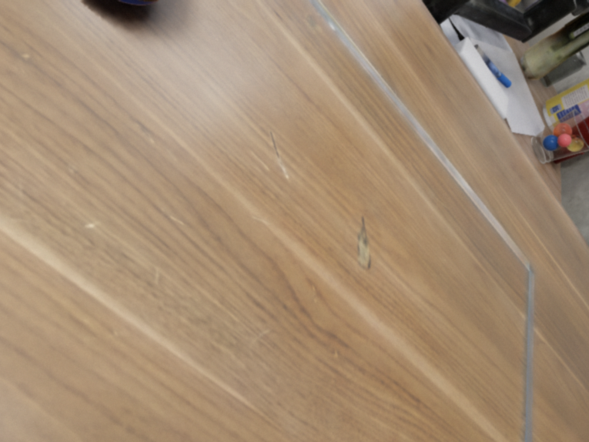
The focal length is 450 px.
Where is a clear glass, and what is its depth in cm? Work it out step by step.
Position in the image: (562, 145)
Opposite edges: (532, 146), (588, 128)
Size in pixels = √((588 − 532)² + (146 − 128)²) = 59 px
True size ≈ 13.3 cm
Distance = focal length × true size ÷ size in pixels = 450 × 13.3 ÷ 59 = 101.4 cm
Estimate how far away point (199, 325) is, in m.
0.246
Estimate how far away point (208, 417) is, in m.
0.233
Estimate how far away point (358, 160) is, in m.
0.406
